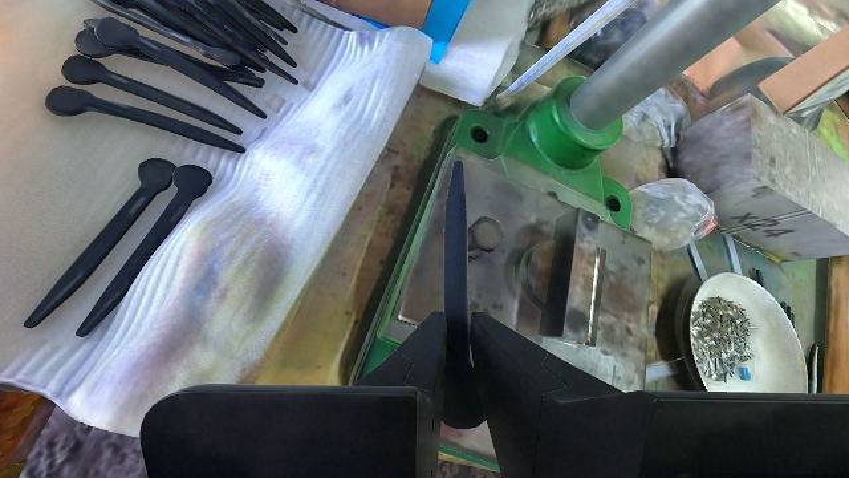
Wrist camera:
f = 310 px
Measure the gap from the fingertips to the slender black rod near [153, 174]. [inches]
7.4 inches

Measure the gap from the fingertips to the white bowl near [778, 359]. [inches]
13.2 inches

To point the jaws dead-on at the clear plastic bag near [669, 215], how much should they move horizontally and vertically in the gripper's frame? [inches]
7.3 inches right, 0.6 inches up

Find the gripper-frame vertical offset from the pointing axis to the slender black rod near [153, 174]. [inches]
1.9 inches up

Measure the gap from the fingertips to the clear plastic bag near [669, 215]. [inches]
9.5 inches

